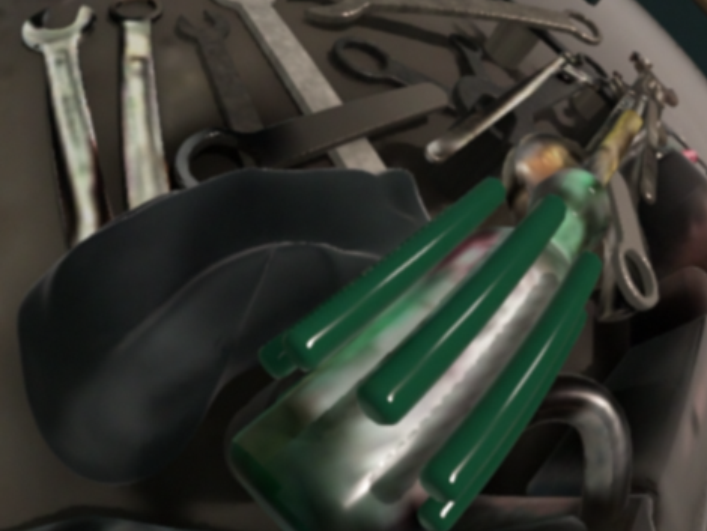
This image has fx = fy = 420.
(1) Who is nearer to the camera, the dark grey crumpled scrap located at (87, 340) or the loose spanner located at (324, 137)?
Solution: dark grey crumpled scrap
(2) I'd like the distance from the camera to the spot at pixel (521, 507). Measure in cm. Number only.
Solution: 8.2
(3) Say the depth of the spot at pixel (78, 199). Measure in cm. Number only.
Solution: 10.1
(4) How far back from the lens is the spot at pixel (485, 507) (cm)? Number only.
Solution: 9.0
(5) Please compute the straight-line distance between the loose spanner located at (324, 137) and the dark grey crumpled scrap located at (87, 340). Measure in cm. Number only.
Solution: 10.0
(6) Please report the distance between the lens and the spot at pixel (494, 513). Measure in cm. Number only.
Solution: 8.5
(7) Could you estimate how far the spot at pixel (202, 187) is from the camera (cm)? Number only.
Solution: 7.1
